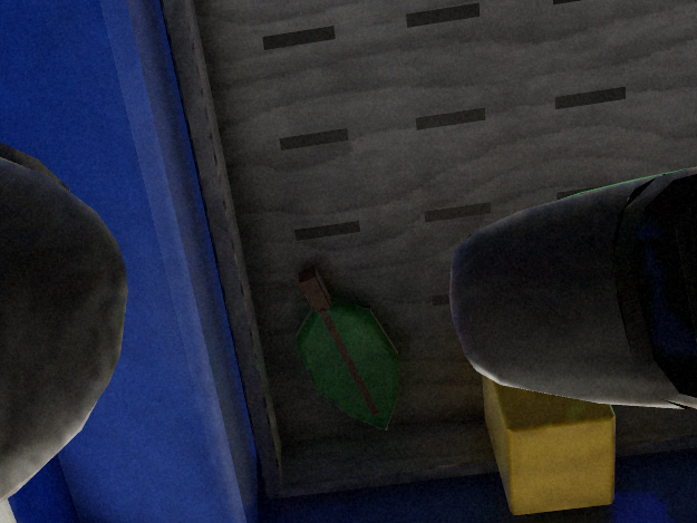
Of the leaf at pixel [349, 333] and the spot at pixel [35, 147], which one is farther from the camera?

The leaf at pixel [349, 333]

Of the spot at pixel [589, 380] and the spot at pixel [612, 180], which one is farther from the camera?

The spot at pixel [612, 180]

Distance of the spot at pixel [315, 289] from the lens in inches? A rough figure will do.

About 7 in

